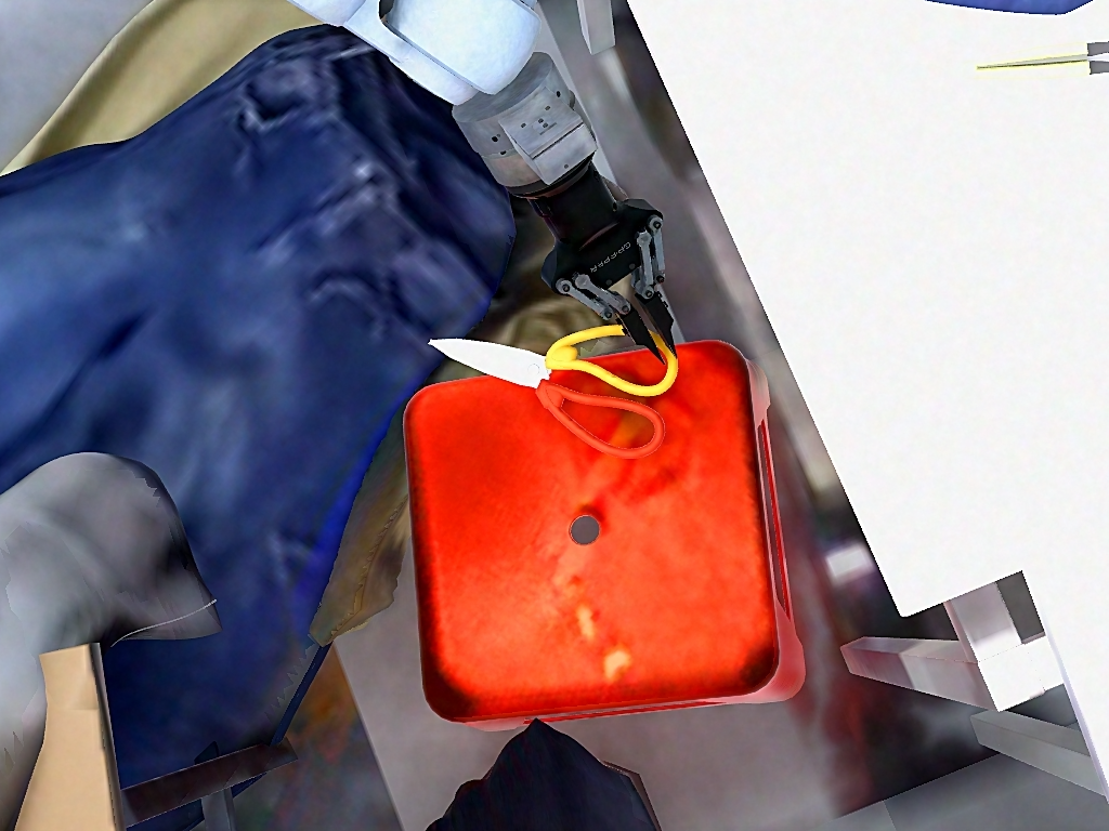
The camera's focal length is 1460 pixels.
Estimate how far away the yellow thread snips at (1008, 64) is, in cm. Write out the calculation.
True span: about 7.1 cm
Edge pixels: (961, 68), (1087, 58)
Apparent span = sqrt((1087 - 961)^2 + (68 - 58)^2) = 126 px
Distance from the camera = focal length * true span / apparent span = 1460 * 7.1 / 126 = 82.3 cm
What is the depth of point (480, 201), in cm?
152.6
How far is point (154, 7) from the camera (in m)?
1.71
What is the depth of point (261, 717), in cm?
149.4
